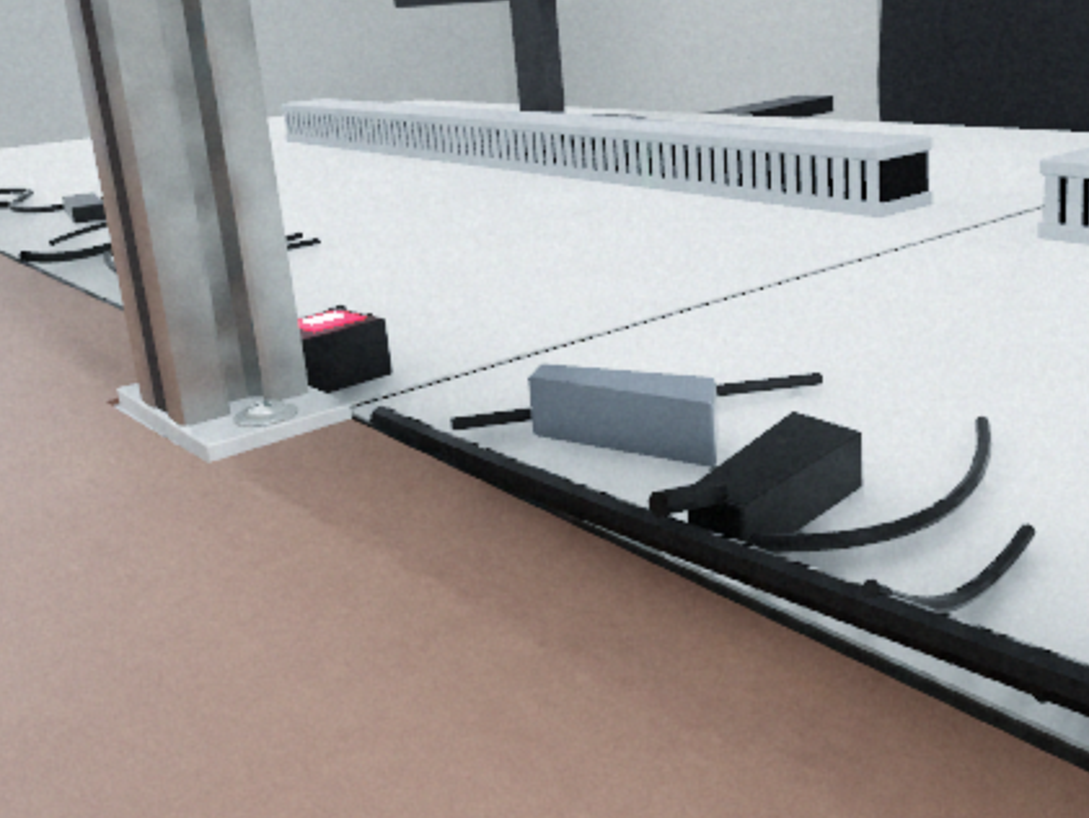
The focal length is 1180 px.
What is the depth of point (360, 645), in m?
0.229
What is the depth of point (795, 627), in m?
0.254
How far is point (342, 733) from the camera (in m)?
0.201
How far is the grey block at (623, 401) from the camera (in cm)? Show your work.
Physical size ≈ 2.4 cm
Endpoints: (620, 449), (626, 370)
Size in the image = √((626 − 620)² + (449 − 370)²) = 79 px
Depth = focal length × physical size / size in the image = 1180 × 2.4 / 79 = 35.8 cm
